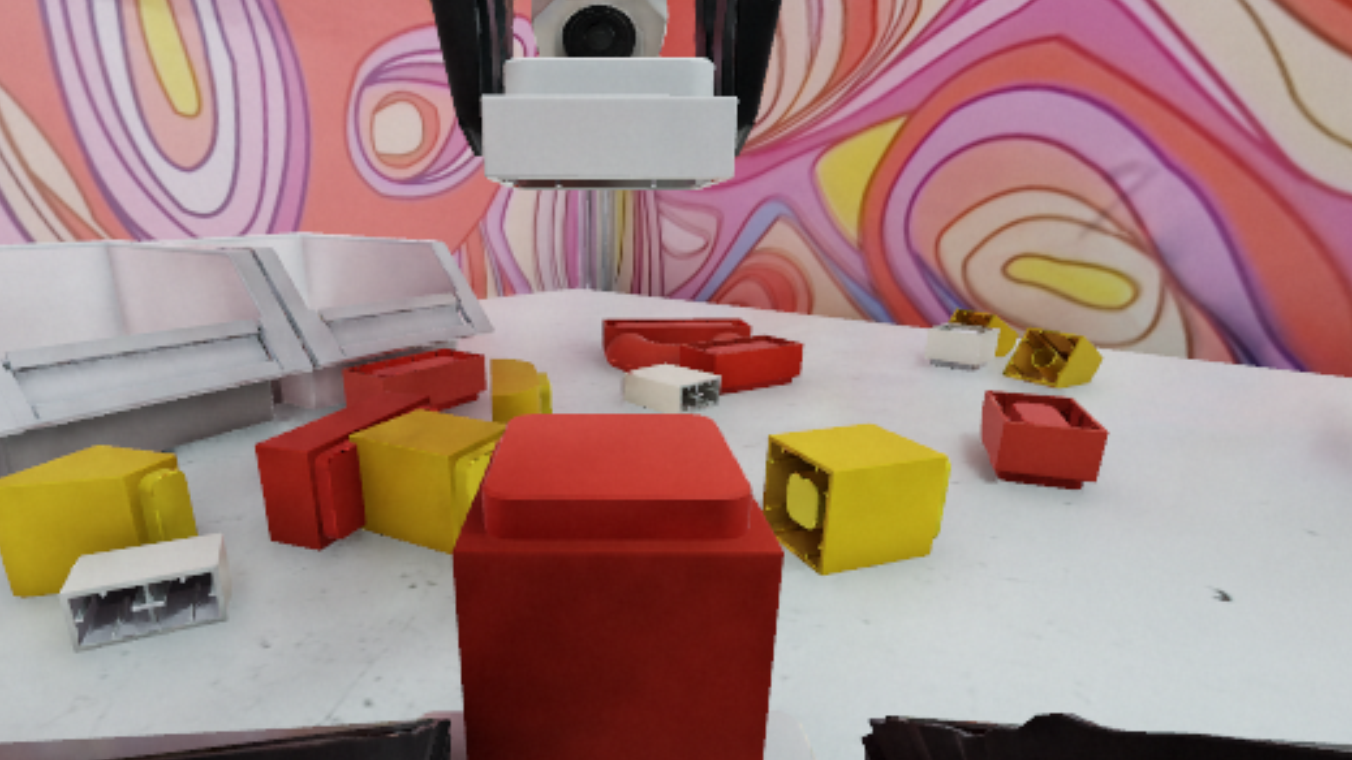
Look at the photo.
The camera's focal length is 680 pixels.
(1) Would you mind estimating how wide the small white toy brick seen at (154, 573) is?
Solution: 2.3 cm
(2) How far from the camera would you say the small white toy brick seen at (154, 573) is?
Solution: 16.0 cm
